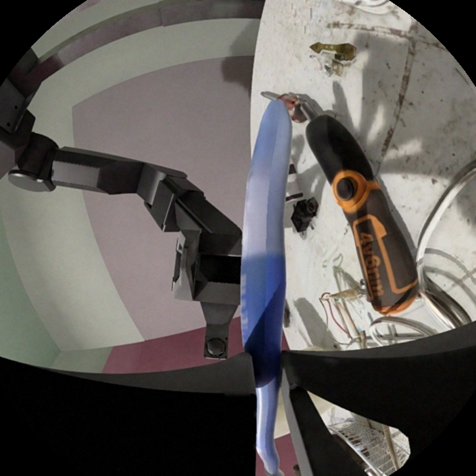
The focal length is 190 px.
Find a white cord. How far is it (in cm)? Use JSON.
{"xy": [414, 325], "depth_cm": 7.0}
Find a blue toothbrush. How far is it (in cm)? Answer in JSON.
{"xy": [263, 306], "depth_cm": 5.5}
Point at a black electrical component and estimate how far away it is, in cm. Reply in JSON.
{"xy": [299, 220], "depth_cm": 26.9}
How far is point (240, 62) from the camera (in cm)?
105.3
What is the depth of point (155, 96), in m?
1.005
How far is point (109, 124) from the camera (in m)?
0.979
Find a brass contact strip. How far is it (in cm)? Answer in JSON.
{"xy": [339, 49], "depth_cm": 9.1}
